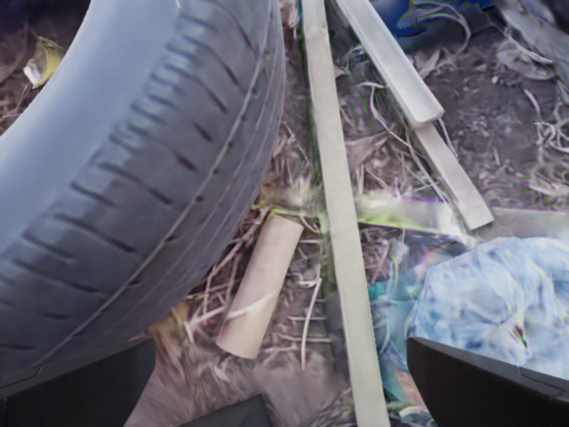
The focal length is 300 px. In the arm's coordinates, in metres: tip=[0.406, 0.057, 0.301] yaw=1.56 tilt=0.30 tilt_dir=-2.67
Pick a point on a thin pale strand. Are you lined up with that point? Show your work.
Thin pale strand: pixel (302, 350)
Spot straight below the gripper: (312, 316)
Offset right in the image: about -0.010 m
Offset up in the image: about -0.029 m
Image right, in the arm's axes = (cos(yaw), sin(yaw)) = (cos(1.56), sin(1.56)) = (0.011, 1.000)
Image up, in the arm's axes = (-sin(yaw), cos(yaw)) = (-1.000, 0.011)
Move = offset right * image right + offset up * image up = -0.010 * (0.011, 1.000) + (-0.029) * (-1.000, 0.011) = (0.029, -0.010) m
Goal = tip + move = (0.406, 0.057) + (0.029, -0.010) = (0.435, 0.047) m
Distance to move = sqrt(0.029^2 + (-0.010)^2) = 0.031 m
Lined up (within 0.02 m)? 0.031 >= 0.02, so no
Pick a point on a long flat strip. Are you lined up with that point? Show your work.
Long flat strip: pixel (346, 257)
Spot straight below the gripper: (312, 316)
Offset right in the image: about 0.035 m
Offset up in the image: about 0.054 m
Image right, in the arm's axes = (cos(yaw), sin(yaw)) = (cos(1.56), sin(1.56)) = (0.011, 1.000)
Image up, in the arm's axes = (-sin(yaw), cos(yaw)) = (-1.000, 0.011)
Move = offset right * image right + offset up * image up = 0.035 * (0.011, 1.000) + 0.054 * (-1.000, 0.011) = (-0.054, 0.036) m
Goal = tip + move = (0.406, 0.057) + (-0.054, 0.036) = (0.352, 0.093) m
Distance to move = sqrt((-0.054)^2 + 0.036^2) = 0.065 m
Lined up (within 0.02 m)? 0.065 >= 0.02, so no
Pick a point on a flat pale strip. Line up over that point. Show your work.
Flat pale strip: pixel (382, 43)
Spot straight below the gripper: (312, 316)
Offset right in the image: about 0.085 m
Offset up in the image: about 0.277 m
Image right, in the arm's axes = (cos(yaw), sin(yaw)) = (cos(1.56), sin(1.56)) = (0.011, 1.000)
Image up, in the arm's axes = (-sin(yaw), cos(yaw)) = (-1.000, 0.011)
Move = offset right * image right + offset up * image up = 0.085 * (0.011, 1.000) + 0.277 * (-1.000, 0.011) = (-0.276, 0.088) m
Goal = tip + move = (0.406, 0.057) + (-0.276, 0.088) = (0.130, 0.145) m
Distance to move = sqrt((-0.276)^2 + 0.088^2) = 0.290 m
Lined up before moving (within 0.02 m)? 0.290 >= 0.02, so no
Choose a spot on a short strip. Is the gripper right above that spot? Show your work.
Short strip: pixel (446, 168)
Spot straight below the gripper: (312, 316)
Offset right in the image: about 0.138 m
Offset up in the image: about 0.141 m
Image right, in the arm's axes = (cos(yaw), sin(yaw)) = (cos(1.56), sin(1.56)) = (0.011, 1.000)
Image up, in the arm's axes = (-sin(yaw), cos(yaw)) = (-1.000, 0.011)
Move = offset right * image right + offset up * image up = 0.138 * (0.011, 1.000) + 0.141 * (-1.000, 0.011) = (-0.139, 0.140) m
Goal = tip + move = (0.406, 0.057) + (-0.139, 0.140) = (0.267, 0.197) m
Distance to move = sqrt((-0.139)^2 + 0.140^2) = 0.197 m
Lined up (within 0.02 m)? 0.197 >= 0.02, so no
